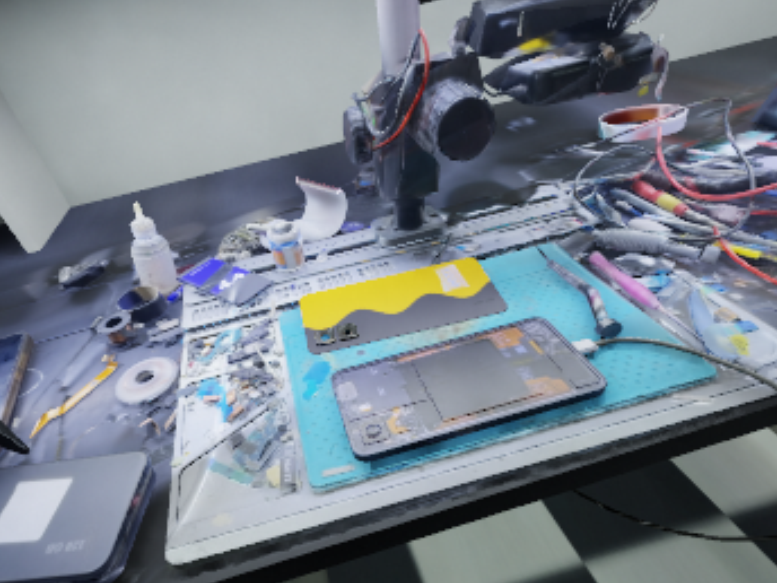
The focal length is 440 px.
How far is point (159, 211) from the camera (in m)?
0.661
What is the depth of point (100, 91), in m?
0.653
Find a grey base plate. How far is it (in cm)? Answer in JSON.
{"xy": [504, 227], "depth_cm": 43.3}
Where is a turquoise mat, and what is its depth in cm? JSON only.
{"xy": [624, 360], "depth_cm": 28.7}
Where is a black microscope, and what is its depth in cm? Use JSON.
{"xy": [531, 12], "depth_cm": 31.9}
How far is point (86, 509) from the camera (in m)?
0.254
